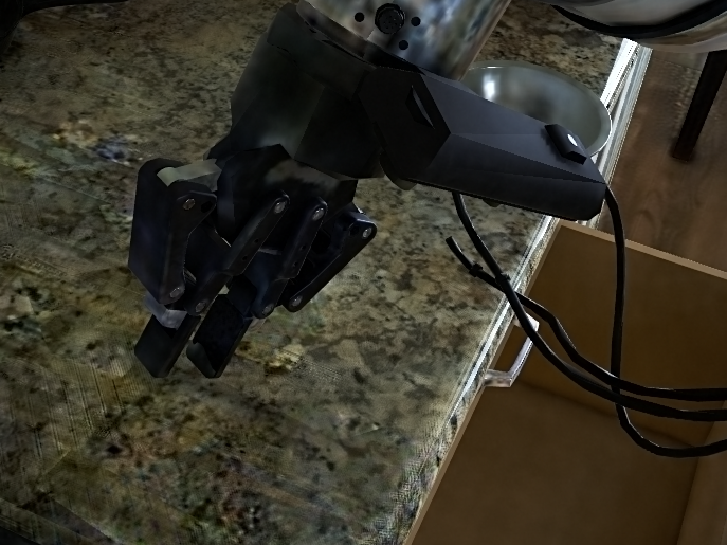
1. Is the spot at pixel (x=31, y=527) nearer the camera than the spot at pixel (x=516, y=457), or is it the reverse? Tell me briefly.
The spot at pixel (x=31, y=527) is nearer.
2. Does the spot at pixel (x=192, y=458) appear deeper in the image than the spot at pixel (x=661, y=470)? Yes or no?
no
3. Depth reading at the spot at pixel (x=652, y=364)? Tell me briefly.
Maybe 1.265 m.
4. I want to know how far the spot at pixel (x=243, y=23) is from the camera. Tell me briefly.
Roughly 1.036 m.
5. Estimate depth: the spot at pixel (x=529, y=95). Tell me briefly.
Around 0.942 m.
6. Can you measure the spot at pixel (x=661, y=470) to the spot at pixel (x=516, y=457)? Tell me briefly.
0.160 m
7. What distance separates the spot at pixel (x=31, y=527) from the spot at pixel (x=652, y=364)? Tell me briefly.
My estimate is 0.811 m.
8. If I drew a straight line from the spot at pixel (x=529, y=95) to the spot at pixel (x=243, y=23), how long would it be? Tell me briefly.
I'd say 0.273 m.
